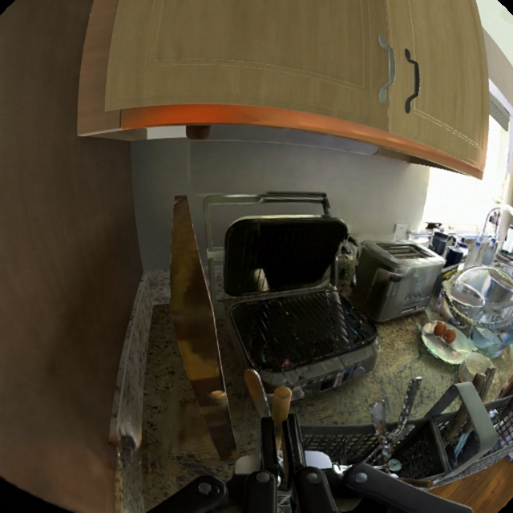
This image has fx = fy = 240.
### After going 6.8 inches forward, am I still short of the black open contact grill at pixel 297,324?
yes

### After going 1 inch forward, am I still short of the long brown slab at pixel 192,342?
yes

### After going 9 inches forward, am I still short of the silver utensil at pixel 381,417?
no

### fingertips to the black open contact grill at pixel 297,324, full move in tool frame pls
right: 78 millimeters, down: 103 millimeters and forward: 386 millimeters

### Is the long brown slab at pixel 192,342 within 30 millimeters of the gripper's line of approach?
no

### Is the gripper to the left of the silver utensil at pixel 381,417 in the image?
yes

